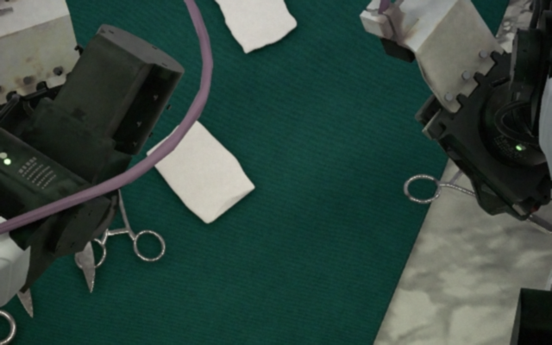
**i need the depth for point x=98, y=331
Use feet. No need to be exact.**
~5ft

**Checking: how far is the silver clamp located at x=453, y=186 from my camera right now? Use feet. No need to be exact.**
~5ft

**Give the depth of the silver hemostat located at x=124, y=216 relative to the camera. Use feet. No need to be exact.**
~5ft

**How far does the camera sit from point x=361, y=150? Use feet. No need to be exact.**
~5ft

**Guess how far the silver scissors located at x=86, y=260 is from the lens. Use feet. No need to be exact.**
~5ft

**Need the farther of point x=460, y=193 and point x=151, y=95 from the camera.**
point x=460, y=193

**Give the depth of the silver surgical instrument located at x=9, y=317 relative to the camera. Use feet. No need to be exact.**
~5ft

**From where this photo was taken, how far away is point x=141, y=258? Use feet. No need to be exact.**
~5ft

